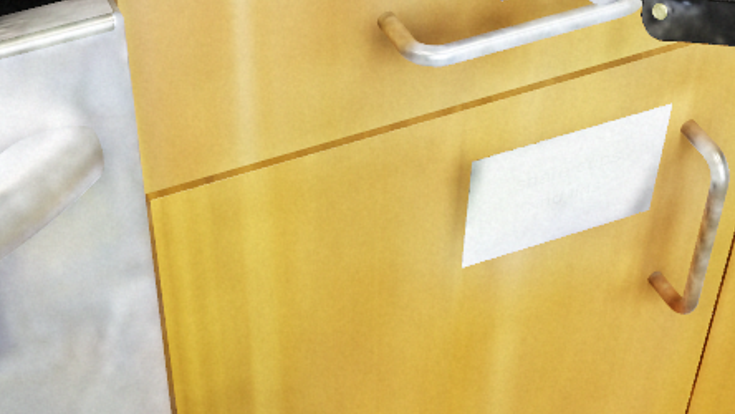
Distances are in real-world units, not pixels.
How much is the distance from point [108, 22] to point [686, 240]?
37.1cm
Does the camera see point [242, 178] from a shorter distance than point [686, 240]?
yes
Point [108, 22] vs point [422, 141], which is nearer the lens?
point [108, 22]
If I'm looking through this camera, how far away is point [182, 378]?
63.9cm
